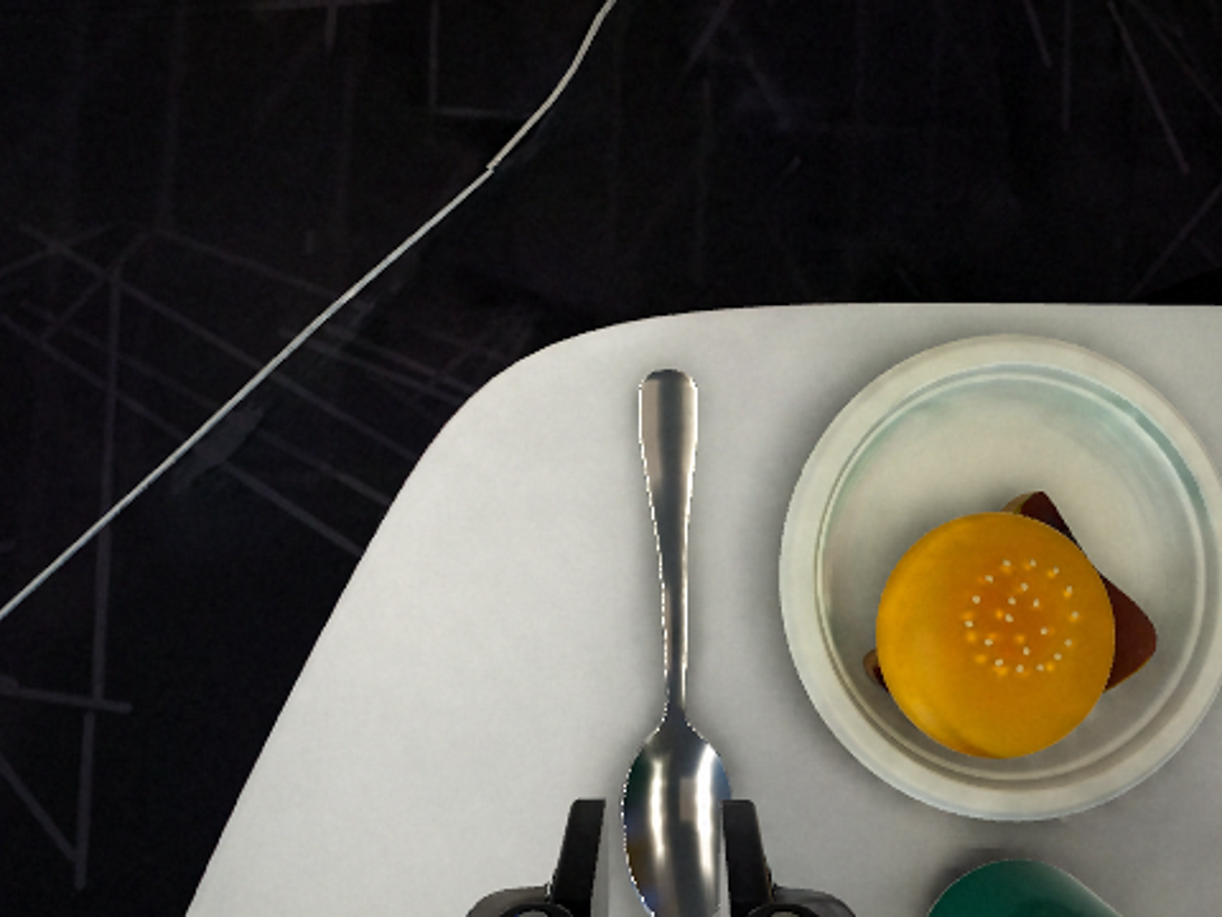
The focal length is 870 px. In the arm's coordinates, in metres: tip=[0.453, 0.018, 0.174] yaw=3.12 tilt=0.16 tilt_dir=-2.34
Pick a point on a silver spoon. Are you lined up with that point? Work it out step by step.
Silver spoon: pixel (663, 767)
Going straight down, the gripper lands at: (630, 711)
Error right in the picture ≈ 0.010 m
Error up in the picture ≈ -0.017 m
Picture right, in the arm's axes = (cos(yaw), sin(yaw)) = (cos(3.12), sin(3.12)) = (-1.000, 0.022)
Picture up, in the arm's axes = (-sin(yaw), cos(yaw)) = (-0.022, -1.000)
Move = error right × picture right + error up × picture up = 0.010 × (-1.000, 0.022) + (-0.017) × (-0.022, -1.000) = (-0.010, 0.017) m
New position = tip + move = (0.453, 0.018) + (-0.010, 0.017) = (0.443, 0.035) m
Distance to move = √((-0.010)² + 0.017²) = 0.01972 m
Lined up (within 0.02 m)? 0.01972 < 0.02, so yes
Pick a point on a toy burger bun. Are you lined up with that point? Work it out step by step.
Toy burger bun: pixel (1029, 650)
Going straight down, the gripper lands at: (630, 711)
Error right in the picture ≈ 0.115 m
Error up in the picture ≈ 0.022 m
Picture right, in the arm's axes = (cos(yaw), sin(yaw)) = (cos(3.12), sin(3.12)) = (-1.000, 0.022)
Picture up, in the arm's axes = (-sin(yaw), cos(yaw)) = (-0.022, -1.000)
Move = error right × picture right + error up × picture up = 0.115 × (-1.000, 0.022) + 0.022 × (-0.022, -1.000) = (-0.115, -0.019) m
New position = tip + move = (0.453, 0.018) + (-0.115, -0.019) = (0.338, -0.001) m
Distance to move = √((-0.115)² + (-0.019)²) = 0.117 m
Lined up (within 0.02 m)? 0.117 ≥ 0.02, so no
